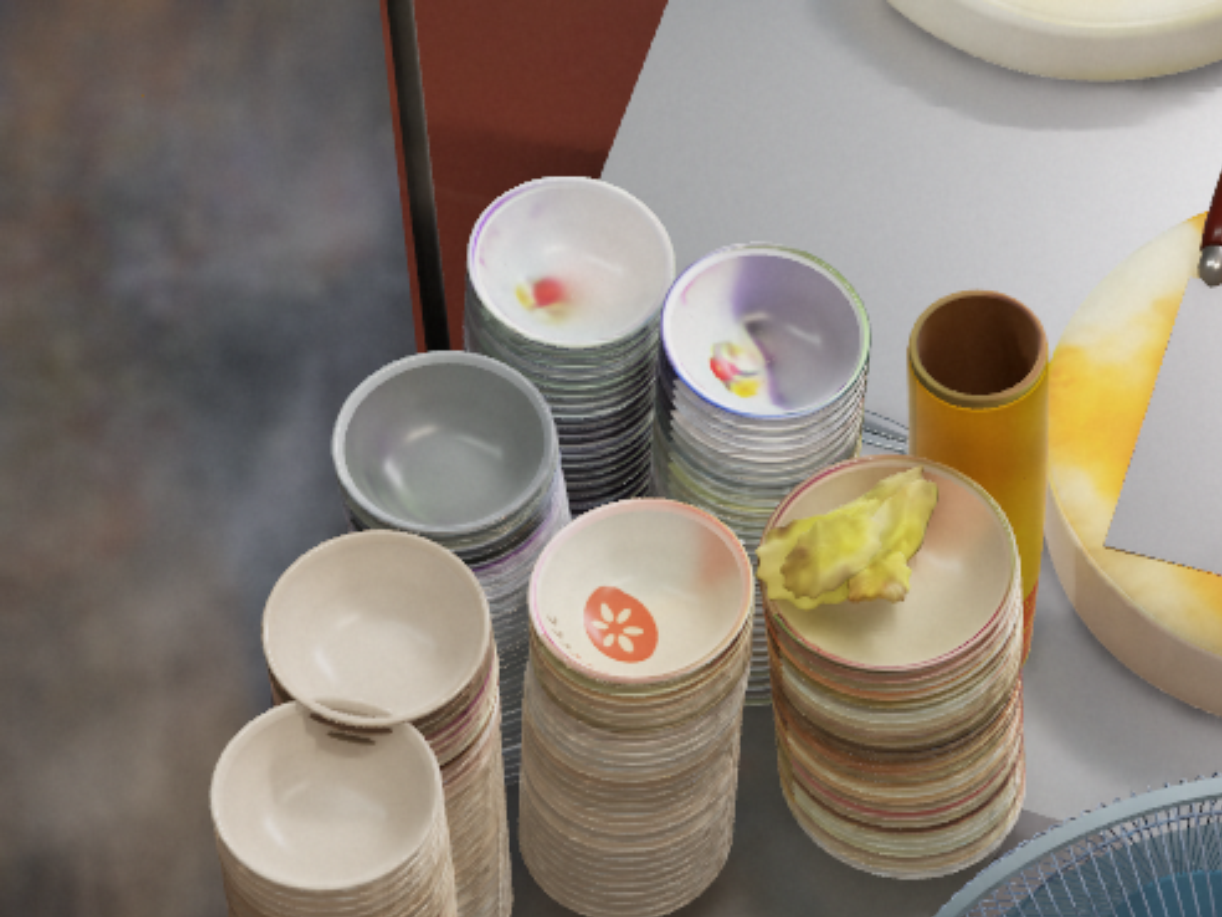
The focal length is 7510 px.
Tell me the width of the ivory bowl at (679, 567) in the real world. Tell me briefly. Answer: About 0.13 m, judging by the image.
Tell me how far into the scene the ivory bowl at (679, 567) sits, measured from the camera. Tell me briefly. Answer: I'd estimate 4.48 m.
